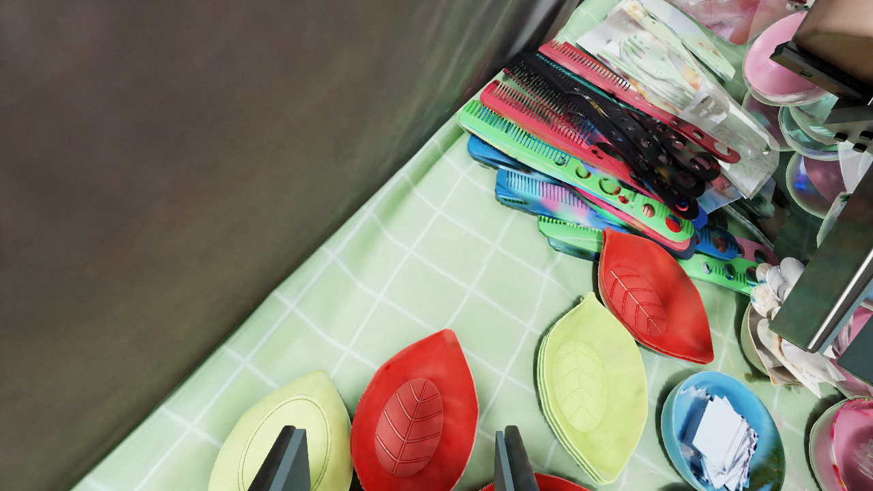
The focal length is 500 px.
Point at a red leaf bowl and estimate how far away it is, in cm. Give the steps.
Location: (401, 449)
Opposite edges: (356, 409), (479, 409)
Apparent span = 479 - 356 = 123 px
Physical span ~ 7.4 cm
Distance = focal length * physical span / apparent span = 500 * 7.4 / 123 = 30.1 cm
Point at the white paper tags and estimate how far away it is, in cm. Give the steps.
Location: (726, 462)
Opposite edges: (698, 467), (749, 426)
Apparent span = sqrt((749 - 698)**2 + (467 - 426)**2) = 65 px
Physical span ~ 4.4 cm
Distance = focal length * physical span / apparent span = 500 * 4.4 / 65 = 33.8 cm
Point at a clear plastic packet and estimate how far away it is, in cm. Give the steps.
Location: (659, 67)
Opposite edges: (603, 19), (771, 175)
Apparent span = sqrt((771 - 603)**2 + (175 - 19)**2) = 229 px
Physical span ~ 21.0 cm
Distance = focal length * physical span / apparent span = 500 * 21.0 / 229 = 45.9 cm
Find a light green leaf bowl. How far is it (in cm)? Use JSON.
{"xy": [575, 379], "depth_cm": 33.7}
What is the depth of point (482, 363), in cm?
33.9
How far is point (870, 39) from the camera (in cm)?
14.5
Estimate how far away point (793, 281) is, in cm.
38.7
